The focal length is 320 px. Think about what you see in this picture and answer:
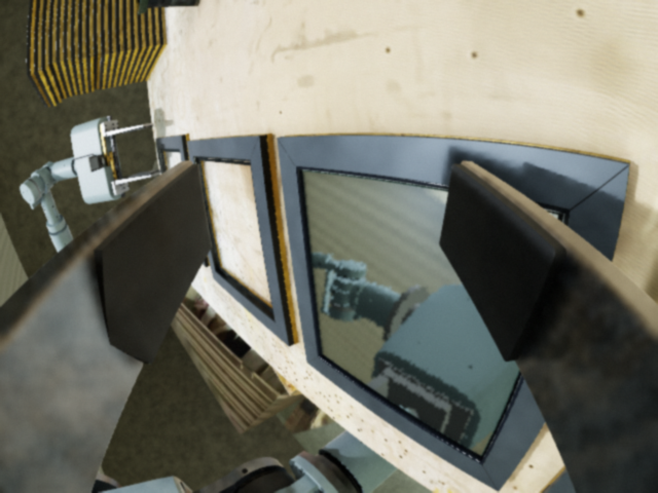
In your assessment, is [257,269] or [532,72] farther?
[257,269]

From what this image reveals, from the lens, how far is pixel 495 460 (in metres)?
0.147

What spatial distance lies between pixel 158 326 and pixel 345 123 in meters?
0.158

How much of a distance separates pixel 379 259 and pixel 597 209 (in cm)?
12.0

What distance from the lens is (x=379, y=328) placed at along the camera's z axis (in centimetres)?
20.1

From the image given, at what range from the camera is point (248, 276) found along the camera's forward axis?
381 mm

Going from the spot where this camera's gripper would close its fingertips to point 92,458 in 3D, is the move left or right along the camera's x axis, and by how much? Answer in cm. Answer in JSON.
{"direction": "left", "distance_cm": 3.9}

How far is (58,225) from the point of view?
542mm

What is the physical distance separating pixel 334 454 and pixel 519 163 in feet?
1.365

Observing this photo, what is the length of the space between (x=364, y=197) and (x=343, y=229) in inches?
1.17

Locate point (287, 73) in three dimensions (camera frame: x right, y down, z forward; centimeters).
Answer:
(-3.0, -12.5, 20.7)

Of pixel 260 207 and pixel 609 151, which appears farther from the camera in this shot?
pixel 260 207

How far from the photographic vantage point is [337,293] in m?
0.226

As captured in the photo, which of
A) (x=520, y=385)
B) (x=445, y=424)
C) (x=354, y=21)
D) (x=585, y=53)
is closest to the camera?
(x=585, y=53)

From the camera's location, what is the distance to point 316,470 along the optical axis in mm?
336

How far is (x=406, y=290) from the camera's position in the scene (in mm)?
173

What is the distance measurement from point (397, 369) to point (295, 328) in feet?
0.467

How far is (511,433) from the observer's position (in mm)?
135

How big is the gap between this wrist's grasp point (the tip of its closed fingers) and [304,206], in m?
0.130

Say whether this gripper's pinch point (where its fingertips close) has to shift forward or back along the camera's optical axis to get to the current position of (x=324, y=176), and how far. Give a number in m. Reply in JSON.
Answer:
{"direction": "forward", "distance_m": 0.102}

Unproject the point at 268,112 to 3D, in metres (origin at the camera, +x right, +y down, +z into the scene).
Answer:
(-0.048, -0.108, 0.240)

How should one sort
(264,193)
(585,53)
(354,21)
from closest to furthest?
(585,53), (354,21), (264,193)

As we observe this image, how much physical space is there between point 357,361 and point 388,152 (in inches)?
6.22

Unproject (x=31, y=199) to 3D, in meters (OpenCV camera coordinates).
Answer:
(-0.608, -0.096, 0.451)

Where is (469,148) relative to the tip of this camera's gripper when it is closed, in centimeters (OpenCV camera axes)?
(5.7, -2.7, 2.2)

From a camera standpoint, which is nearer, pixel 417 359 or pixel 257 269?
pixel 417 359

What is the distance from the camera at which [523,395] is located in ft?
0.410
